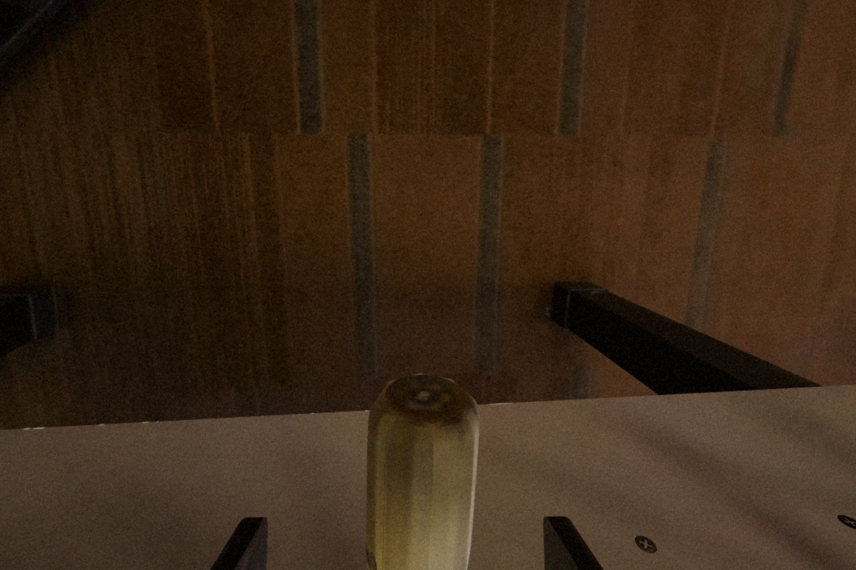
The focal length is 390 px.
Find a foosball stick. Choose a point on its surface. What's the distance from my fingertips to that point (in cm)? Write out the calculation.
Where the fingertips would meet: at (404, 523), depth ≈ 12.6 cm
Foosball stick: at (421, 424), depth ≈ 11.6 cm
Ahead = object depth - fingertip depth = 11.6 - 12.6 = -1.0 cm
Right of the fingertips ≈ 0.5 cm
Down from the fingertips ≈ -3.7 cm
Straight-line distance = √(ahead² + right² + down²) = √((-1.0)² + 0.5² + (-3.7)²) = 3.9 cm
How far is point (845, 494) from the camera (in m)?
0.319
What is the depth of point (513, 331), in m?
1.048
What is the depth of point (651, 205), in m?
1.033
